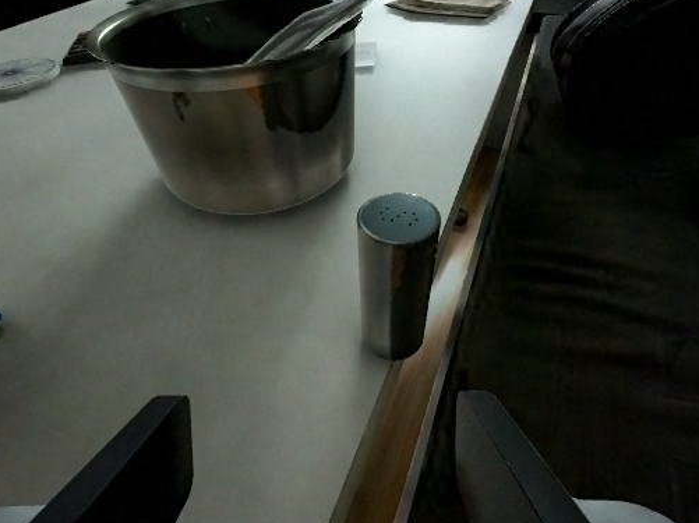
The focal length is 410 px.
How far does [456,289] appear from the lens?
1.182 metres

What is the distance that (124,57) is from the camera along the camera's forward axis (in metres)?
0.281

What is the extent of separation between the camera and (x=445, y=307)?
1138mm

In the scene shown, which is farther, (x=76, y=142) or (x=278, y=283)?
(x=76, y=142)

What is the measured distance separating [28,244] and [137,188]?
0.081 meters

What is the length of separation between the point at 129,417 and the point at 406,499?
318 mm

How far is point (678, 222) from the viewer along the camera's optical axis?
0.573 metres

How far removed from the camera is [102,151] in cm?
36.2

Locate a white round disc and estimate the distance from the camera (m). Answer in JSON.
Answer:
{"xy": [35, 67], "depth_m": 0.492}

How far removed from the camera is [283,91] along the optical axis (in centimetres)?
22.6

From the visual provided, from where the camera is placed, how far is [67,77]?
0.490 meters

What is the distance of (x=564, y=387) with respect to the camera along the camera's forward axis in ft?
1.351

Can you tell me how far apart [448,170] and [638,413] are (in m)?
0.302

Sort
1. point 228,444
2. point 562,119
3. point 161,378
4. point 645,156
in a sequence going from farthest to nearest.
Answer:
point 562,119
point 645,156
point 161,378
point 228,444

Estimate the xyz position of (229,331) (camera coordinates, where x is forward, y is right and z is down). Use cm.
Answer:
(22.1, -6.5, 3.8)

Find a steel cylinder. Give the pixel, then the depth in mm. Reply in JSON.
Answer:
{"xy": [399, 233], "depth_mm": 150}

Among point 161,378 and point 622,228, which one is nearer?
point 161,378

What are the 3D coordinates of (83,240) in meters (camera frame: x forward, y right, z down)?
(0.279, -0.182, -0.014)

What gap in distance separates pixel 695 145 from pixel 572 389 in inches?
22.92
